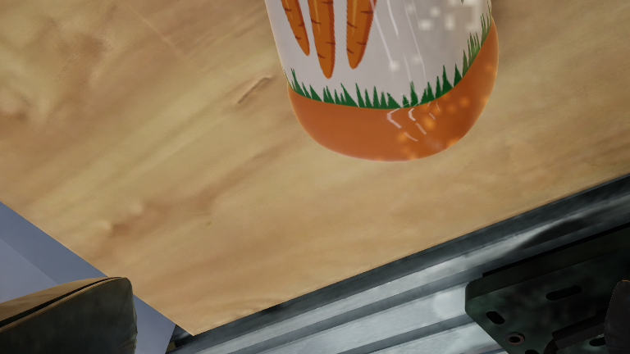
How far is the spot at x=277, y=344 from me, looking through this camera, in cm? 40.8 cm
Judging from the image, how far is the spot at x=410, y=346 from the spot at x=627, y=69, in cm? 19.9 cm
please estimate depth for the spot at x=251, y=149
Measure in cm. 29.3 cm
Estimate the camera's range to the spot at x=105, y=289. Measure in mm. 107 mm
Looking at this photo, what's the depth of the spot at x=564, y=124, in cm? 25.6 cm
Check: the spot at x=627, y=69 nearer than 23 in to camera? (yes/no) Yes
